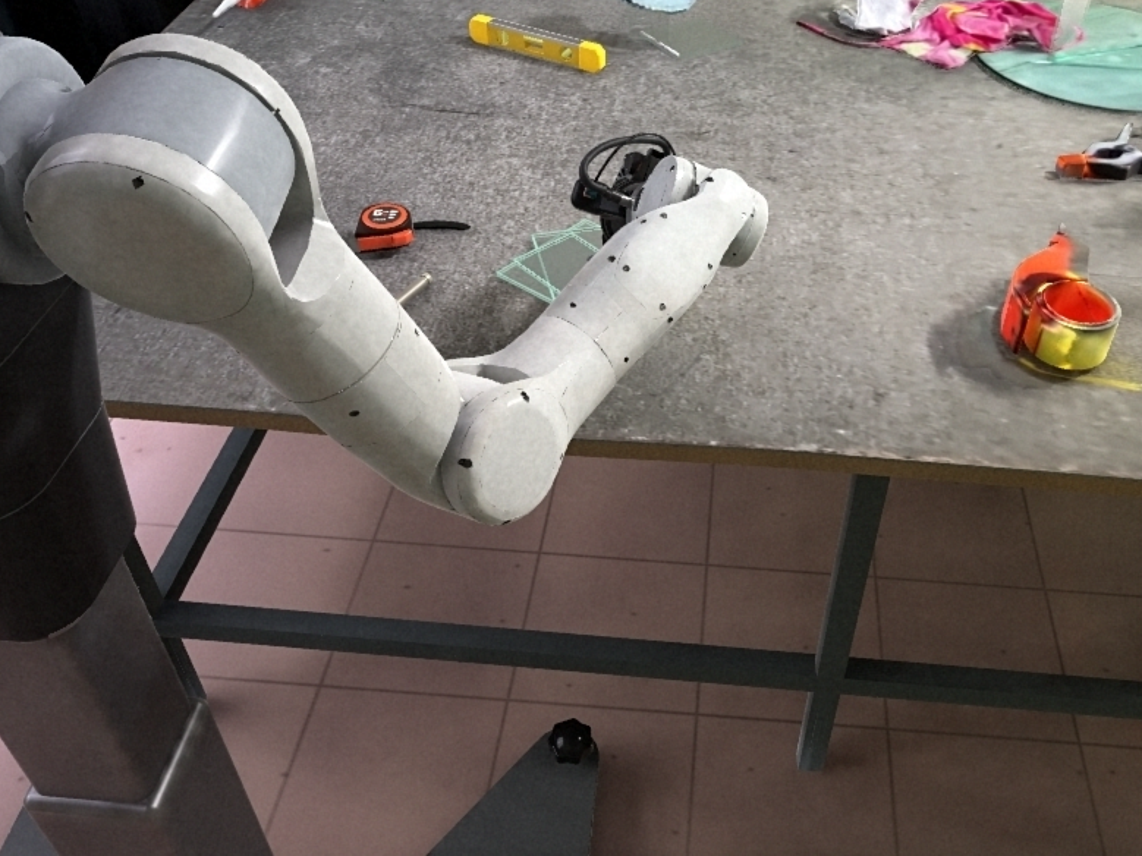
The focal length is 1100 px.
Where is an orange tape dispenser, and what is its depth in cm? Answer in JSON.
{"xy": [1060, 285], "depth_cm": 118.7}
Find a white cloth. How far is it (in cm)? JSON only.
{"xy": [886, 12], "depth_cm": 177.8}
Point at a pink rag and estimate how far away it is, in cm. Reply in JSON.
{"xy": [953, 22], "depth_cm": 176.4}
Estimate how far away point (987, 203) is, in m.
1.417
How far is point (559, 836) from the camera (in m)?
1.504
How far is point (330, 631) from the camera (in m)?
1.518
